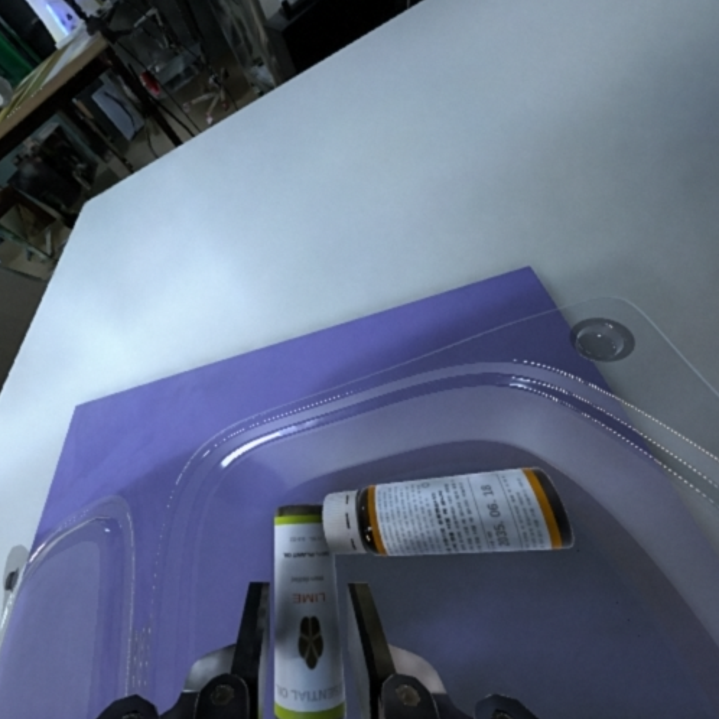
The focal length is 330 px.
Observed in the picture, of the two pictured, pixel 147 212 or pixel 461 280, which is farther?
pixel 147 212

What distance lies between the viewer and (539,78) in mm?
239

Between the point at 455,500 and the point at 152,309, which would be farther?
the point at 152,309

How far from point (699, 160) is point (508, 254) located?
0.090m

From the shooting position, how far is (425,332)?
18.1cm

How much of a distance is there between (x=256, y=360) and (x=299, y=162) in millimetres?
202

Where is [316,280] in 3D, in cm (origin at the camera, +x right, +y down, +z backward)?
(-3.4, -5.8, -21.8)

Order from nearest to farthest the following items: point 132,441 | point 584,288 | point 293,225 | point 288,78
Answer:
point 584,288, point 132,441, point 293,225, point 288,78

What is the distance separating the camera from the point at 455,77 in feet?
0.876

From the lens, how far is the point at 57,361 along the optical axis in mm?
265

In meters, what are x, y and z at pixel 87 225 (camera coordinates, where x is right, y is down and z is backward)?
(-0.384, -0.192, -0.372)

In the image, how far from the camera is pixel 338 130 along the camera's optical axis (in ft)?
0.935

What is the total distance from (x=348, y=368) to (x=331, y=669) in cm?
11.7

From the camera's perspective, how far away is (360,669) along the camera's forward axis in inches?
4.17

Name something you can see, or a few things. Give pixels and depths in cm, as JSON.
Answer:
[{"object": "white bottle", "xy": [306, 618], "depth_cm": 12.0}]

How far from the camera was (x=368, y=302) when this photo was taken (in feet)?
0.658

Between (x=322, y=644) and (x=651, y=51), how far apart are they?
35.2 centimetres

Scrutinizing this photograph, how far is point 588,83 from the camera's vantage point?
0.738ft
